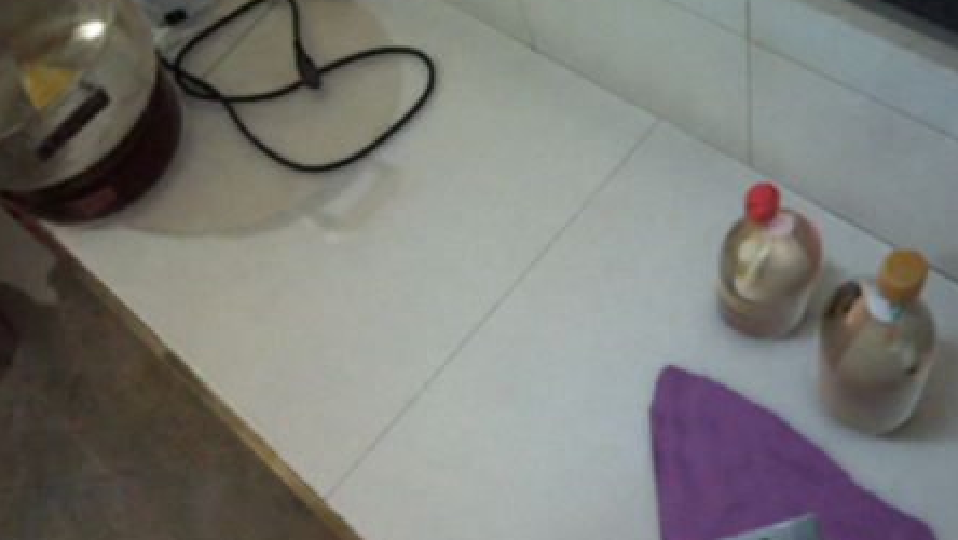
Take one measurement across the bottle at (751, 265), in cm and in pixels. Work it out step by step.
Actual size ~ 8.8 cm
Endpoints: (718, 253), (810, 288)
Apparent size = sqrt((810 - 718)**2 + (288 - 253)**2) = 98 px
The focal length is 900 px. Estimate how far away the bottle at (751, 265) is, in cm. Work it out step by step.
Depth = focal length * actual size / apparent size = 900 * 8.8 / 98 = 80.8 cm
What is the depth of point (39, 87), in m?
1.20
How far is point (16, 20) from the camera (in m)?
1.23
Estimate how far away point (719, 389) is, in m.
0.92
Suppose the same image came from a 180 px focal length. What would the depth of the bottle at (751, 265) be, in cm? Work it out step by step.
Depth = focal length * actual size / apparent size = 180 * 8.8 / 98 = 16.2 cm
